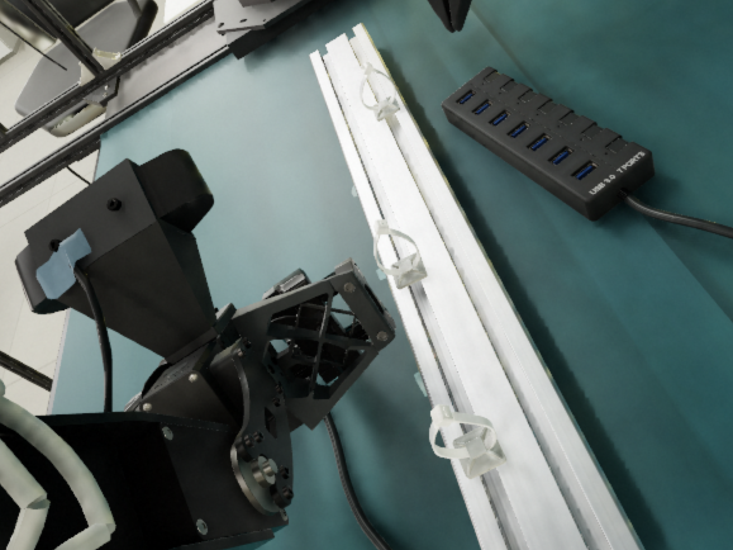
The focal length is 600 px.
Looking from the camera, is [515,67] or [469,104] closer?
[469,104]

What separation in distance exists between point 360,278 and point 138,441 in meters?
0.164

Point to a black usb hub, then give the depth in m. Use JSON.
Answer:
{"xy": [545, 146], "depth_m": 0.386}

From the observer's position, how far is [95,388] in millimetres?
486

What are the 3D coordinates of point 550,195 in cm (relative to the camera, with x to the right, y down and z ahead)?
(11.7, -5.1, 38.8)

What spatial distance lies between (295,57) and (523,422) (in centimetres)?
50.7

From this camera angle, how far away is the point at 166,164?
245 mm

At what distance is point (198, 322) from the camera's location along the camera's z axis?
260mm

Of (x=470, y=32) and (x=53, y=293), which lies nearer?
(x=53, y=293)

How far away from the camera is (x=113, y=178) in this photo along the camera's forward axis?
0.245m

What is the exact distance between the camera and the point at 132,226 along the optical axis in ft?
0.777

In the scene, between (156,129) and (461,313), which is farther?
(156,129)

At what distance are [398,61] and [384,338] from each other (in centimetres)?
34.7

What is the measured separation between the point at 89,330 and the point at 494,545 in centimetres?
41.9

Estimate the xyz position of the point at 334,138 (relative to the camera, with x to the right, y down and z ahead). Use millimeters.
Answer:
(-28, -121, 534)

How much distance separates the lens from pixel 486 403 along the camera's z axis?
0.294 metres

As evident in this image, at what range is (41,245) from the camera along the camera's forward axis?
0.247m

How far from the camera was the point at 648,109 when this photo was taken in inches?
15.45
